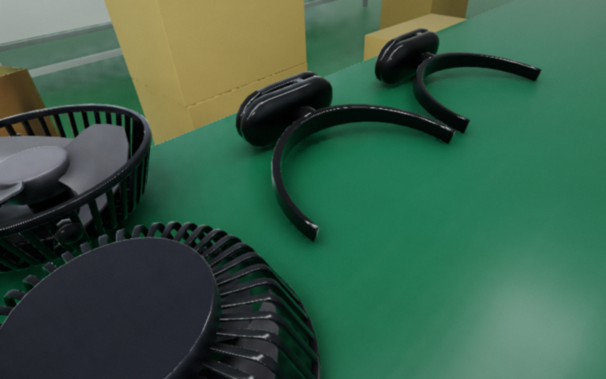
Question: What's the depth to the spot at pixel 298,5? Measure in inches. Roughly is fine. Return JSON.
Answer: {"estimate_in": 52}

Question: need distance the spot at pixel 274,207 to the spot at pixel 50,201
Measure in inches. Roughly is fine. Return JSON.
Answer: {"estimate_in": 6}

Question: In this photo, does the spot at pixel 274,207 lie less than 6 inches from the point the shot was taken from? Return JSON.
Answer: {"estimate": false}

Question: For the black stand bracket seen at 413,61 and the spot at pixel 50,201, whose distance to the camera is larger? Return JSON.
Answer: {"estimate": "black stand bracket seen at 413,61"}

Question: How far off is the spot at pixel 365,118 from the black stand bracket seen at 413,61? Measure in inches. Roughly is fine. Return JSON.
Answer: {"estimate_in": 5}

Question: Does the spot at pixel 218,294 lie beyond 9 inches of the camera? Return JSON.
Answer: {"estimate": false}

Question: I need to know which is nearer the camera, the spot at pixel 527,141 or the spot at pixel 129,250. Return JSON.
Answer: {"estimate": "spot at pixel 129,250"}

